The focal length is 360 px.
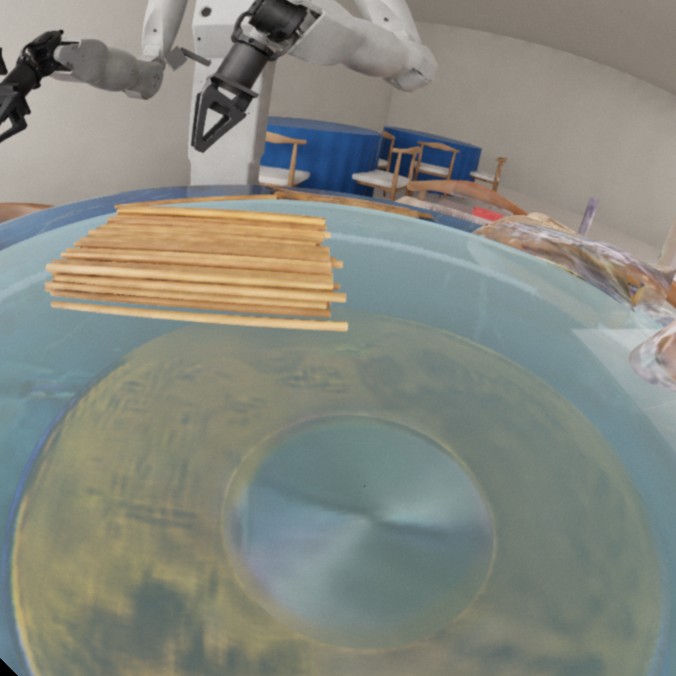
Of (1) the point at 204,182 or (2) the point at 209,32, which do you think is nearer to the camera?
(2) the point at 209,32

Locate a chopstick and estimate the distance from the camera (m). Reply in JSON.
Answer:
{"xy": [187, 277], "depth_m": 0.254}

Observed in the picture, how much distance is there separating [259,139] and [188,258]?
72.0cm

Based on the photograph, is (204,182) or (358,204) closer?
(358,204)

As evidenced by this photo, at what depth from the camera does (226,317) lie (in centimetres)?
25.7

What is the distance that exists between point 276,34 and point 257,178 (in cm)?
62.1

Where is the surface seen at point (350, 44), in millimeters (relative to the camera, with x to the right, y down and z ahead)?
(6, -452, 432)

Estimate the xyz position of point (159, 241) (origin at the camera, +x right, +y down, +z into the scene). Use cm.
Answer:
(-16.3, -8.2, 29.4)

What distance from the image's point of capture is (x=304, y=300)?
0.273 m

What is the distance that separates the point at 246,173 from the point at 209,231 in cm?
59.4

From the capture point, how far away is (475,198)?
1269 millimetres

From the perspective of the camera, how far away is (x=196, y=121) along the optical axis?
0.417 m

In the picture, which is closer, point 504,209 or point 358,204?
point 358,204

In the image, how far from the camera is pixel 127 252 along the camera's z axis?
272mm

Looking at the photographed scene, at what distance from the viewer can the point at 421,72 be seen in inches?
23.85

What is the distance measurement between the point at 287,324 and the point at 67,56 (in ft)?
2.150

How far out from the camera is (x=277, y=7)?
0.324m

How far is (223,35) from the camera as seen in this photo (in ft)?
1.948
